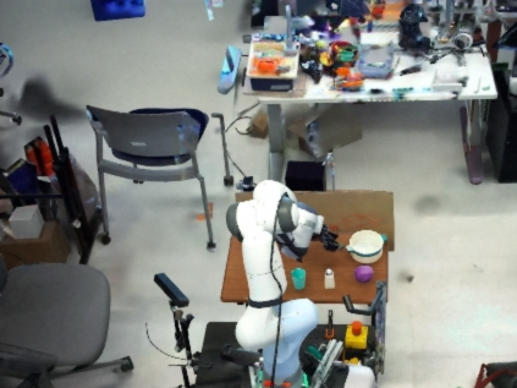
Query: distance from the yellow box at pixel 355,337 to the white pot at pixel 361,242?
Result: Approx. 0.5 m.
